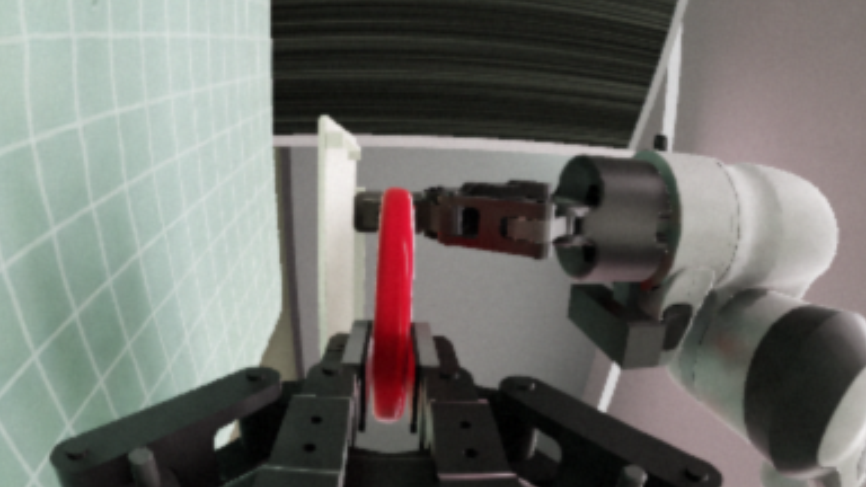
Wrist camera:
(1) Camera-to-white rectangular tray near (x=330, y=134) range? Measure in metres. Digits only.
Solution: 0.151
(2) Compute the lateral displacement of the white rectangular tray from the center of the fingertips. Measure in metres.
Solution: left: 0.021
